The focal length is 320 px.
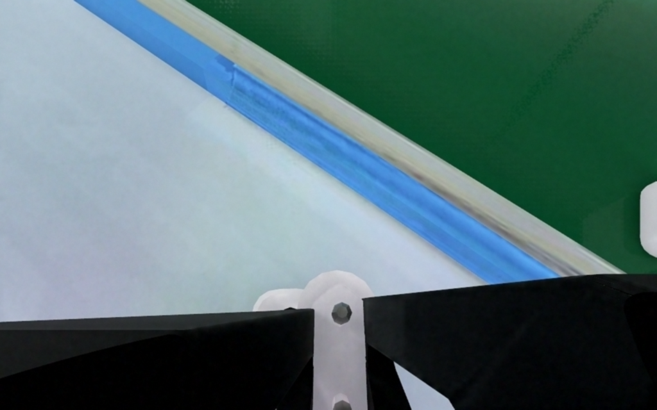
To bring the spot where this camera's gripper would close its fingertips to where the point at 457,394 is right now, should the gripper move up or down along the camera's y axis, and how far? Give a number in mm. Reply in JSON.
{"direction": "up", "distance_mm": 17}

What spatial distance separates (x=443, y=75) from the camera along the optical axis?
0.775ft

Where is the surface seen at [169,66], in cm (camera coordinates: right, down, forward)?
(-10.6, -9.2, 21.4)

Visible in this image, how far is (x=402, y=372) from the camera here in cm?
14.5

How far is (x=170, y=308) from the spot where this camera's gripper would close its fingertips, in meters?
0.104

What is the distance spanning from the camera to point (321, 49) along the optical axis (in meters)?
0.243

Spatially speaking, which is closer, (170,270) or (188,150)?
(170,270)

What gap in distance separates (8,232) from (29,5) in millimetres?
182

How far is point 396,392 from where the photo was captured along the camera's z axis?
65 mm

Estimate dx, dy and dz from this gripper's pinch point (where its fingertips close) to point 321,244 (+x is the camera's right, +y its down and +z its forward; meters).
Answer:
(-0.006, -0.013, 0.081)

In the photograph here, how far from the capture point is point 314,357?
74mm

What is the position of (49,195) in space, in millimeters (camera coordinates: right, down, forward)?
(-152, -5, 175)

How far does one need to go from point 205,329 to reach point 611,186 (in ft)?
0.859

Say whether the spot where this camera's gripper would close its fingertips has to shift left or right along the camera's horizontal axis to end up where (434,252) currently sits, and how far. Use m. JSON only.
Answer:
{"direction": "right", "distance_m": 0.053}

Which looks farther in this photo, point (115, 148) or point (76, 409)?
point (115, 148)

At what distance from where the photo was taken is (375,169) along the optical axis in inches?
6.65

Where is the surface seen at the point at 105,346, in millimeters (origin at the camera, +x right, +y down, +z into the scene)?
(-10, 6, 14)

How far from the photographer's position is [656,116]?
0.745 feet

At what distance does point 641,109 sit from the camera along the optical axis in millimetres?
230

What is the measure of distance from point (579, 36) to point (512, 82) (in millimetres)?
86

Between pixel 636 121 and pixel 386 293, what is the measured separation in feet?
0.732

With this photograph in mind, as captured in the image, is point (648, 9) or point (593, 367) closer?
point (593, 367)

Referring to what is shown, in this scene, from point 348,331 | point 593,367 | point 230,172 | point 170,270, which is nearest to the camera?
point 593,367

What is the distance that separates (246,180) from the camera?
18.2 centimetres

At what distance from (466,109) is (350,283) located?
179 mm

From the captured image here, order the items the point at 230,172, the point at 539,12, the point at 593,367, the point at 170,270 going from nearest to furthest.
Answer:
the point at 593,367 < the point at 170,270 < the point at 230,172 < the point at 539,12

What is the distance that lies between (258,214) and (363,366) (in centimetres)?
11.5
